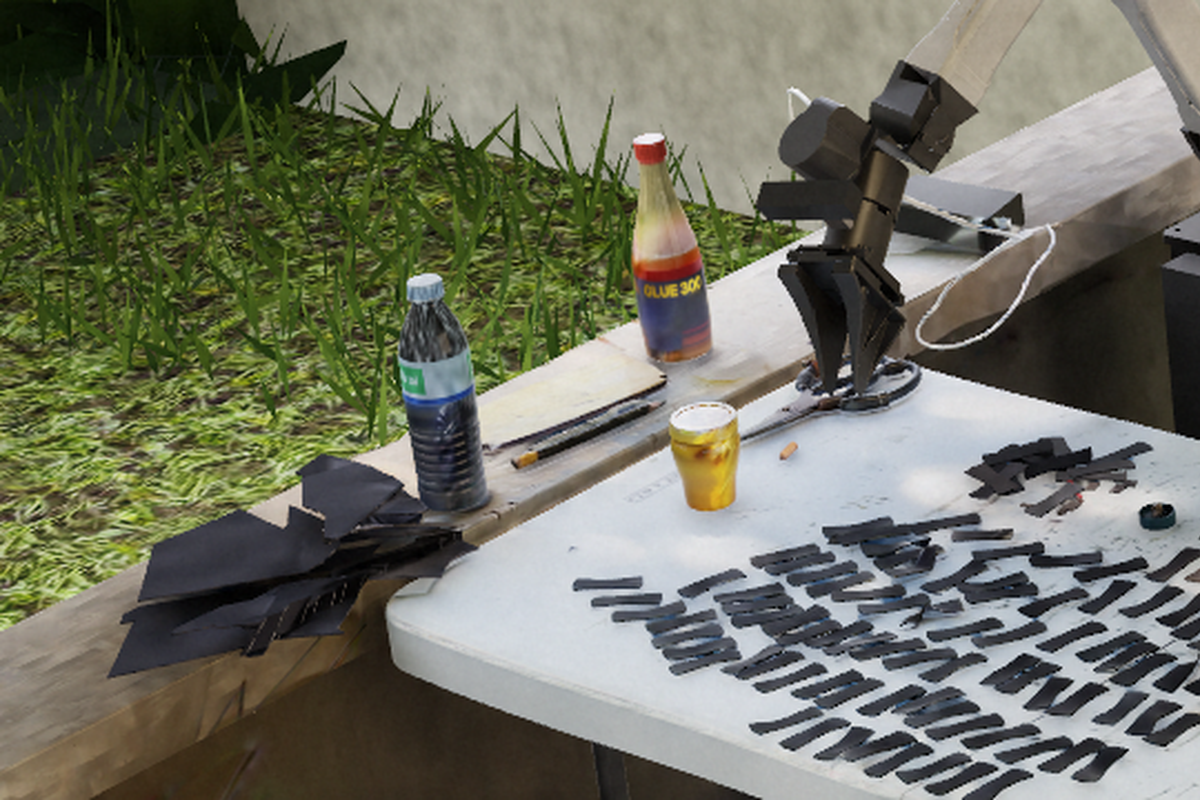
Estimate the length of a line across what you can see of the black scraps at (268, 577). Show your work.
Actual size ~ 30.2 cm
Edge pixels: (115, 660), (417, 497)
Size in pixels = sqrt((417 - 115)**2 + (660 - 497)**2) = 343 px
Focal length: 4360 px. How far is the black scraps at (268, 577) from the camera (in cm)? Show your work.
Distance from the camera = focal length * actual size / size in pixels = 4360 * 30.2 / 343 = 383.9 cm
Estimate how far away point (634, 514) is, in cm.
373.4
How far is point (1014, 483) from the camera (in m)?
3.684
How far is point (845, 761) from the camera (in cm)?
327.4
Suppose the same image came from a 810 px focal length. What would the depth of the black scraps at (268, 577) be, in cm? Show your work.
Distance from the camera = focal length * actual size / size in pixels = 810 * 30.2 / 343 = 71.3 cm
